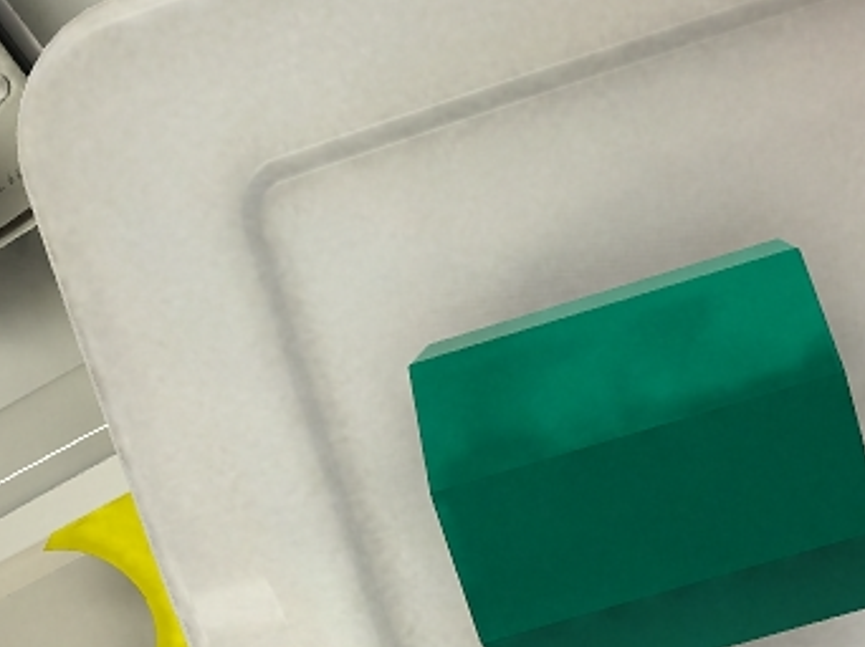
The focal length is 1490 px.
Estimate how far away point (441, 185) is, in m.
0.170
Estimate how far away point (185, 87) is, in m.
0.165
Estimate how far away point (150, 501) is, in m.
0.177
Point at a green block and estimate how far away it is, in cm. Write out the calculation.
Position in the image: (727, 496)
Opposite edges: (442, 530), (857, 413)
Size in the image = √((857 − 442)² + (530 − 413)²) = 431 px
True size ≈ 4.0 cm
Distance = focal length × true size ÷ size in the image = 1490 × 4.0 ÷ 431 = 13.8 cm
